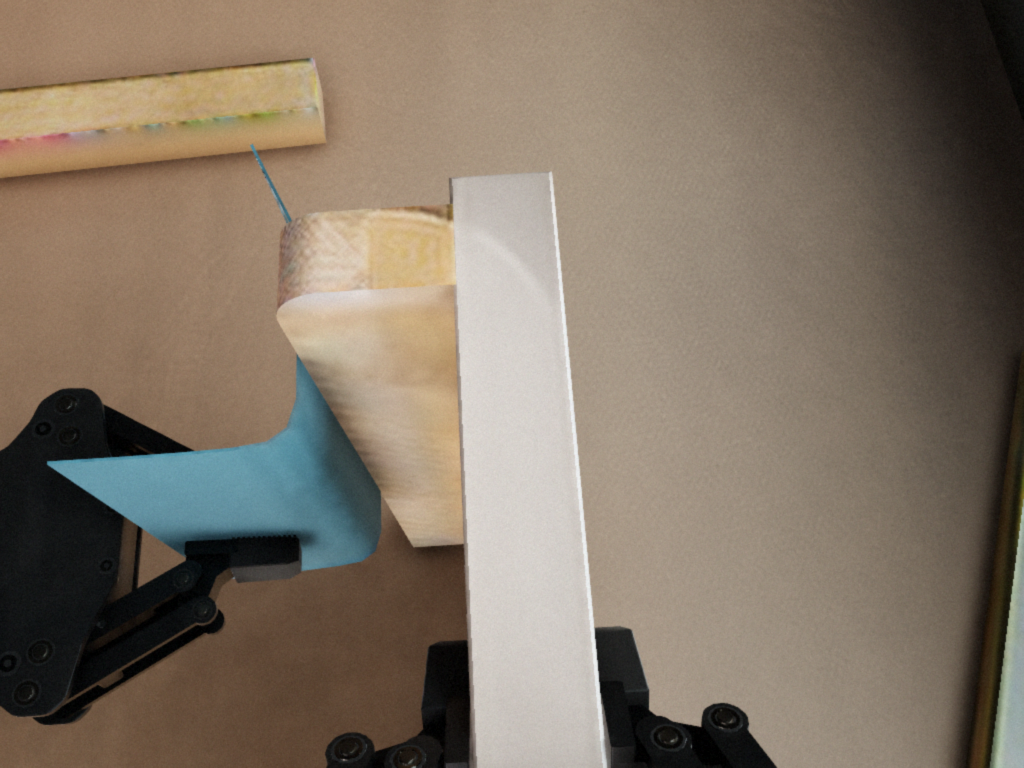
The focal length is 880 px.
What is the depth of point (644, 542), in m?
0.40
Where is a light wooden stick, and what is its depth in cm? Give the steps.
Position in the image: (196, 106)
Opposite edges: (155, 74), (164, 159)
Size in pixels = sqrt((164 - 155)^2 + (159 - 74)^2) = 85 px
Real size: about 4.2 cm
Distance = focal length * real size / size in pixels = 880 * 4.2 / 85 = 43.5 cm
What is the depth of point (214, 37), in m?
0.50
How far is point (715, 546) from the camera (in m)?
0.40
